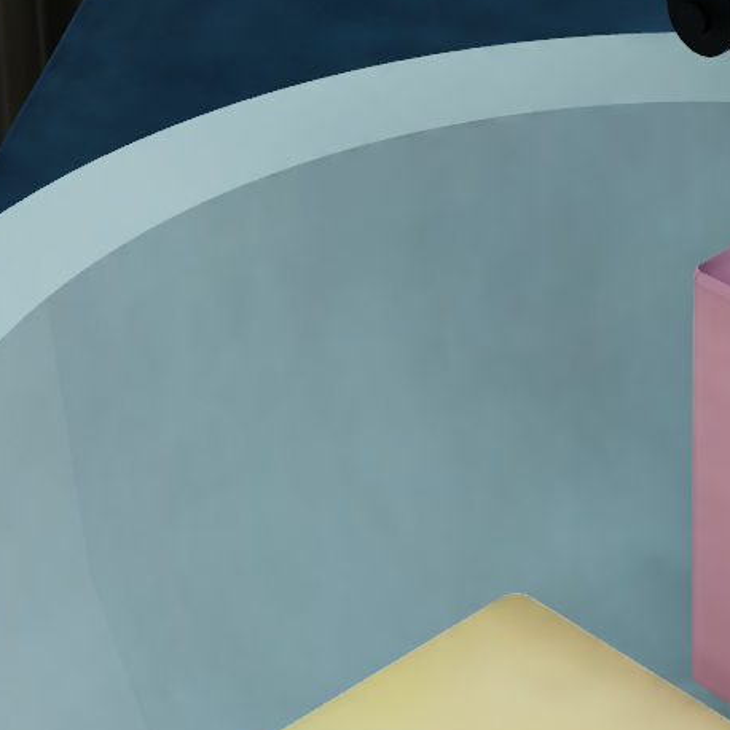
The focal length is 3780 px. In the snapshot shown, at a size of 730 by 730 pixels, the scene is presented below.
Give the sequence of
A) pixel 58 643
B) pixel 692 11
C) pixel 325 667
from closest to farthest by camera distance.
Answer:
pixel 692 11, pixel 58 643, pixel 325 667

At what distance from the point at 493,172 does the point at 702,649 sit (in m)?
0.090

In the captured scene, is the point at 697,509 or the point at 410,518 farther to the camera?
the point at 410,518

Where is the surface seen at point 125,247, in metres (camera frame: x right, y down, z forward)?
(-0.035, -0.017, 0.548)

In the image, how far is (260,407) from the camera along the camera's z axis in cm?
57.8

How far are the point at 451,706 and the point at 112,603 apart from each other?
8.5 centimetres

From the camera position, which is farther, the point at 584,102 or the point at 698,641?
the point at 584,102

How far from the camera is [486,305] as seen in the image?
1.937 ft

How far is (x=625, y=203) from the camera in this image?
0.588m

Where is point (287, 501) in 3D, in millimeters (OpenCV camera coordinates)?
(-12, 21, 585)

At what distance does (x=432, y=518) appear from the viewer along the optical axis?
597 mm

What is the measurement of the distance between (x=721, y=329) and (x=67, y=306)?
3.89 inches

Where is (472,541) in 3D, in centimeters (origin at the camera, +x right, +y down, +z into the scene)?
(1.7, 2.8, 60.0)

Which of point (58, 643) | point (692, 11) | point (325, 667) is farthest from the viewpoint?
point (325, 667)

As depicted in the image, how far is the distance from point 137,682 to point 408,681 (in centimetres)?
8.0

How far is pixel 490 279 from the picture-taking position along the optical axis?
0.589 meters

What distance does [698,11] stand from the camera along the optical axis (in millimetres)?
512

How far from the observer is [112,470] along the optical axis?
55.8 centimetres

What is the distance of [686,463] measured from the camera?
0.604 metres

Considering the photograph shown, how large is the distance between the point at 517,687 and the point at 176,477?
3.57 inches

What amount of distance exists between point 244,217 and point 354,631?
7.3 centimetres

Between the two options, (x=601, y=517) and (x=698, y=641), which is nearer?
(x=698, y=641)

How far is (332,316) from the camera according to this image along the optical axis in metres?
0.580
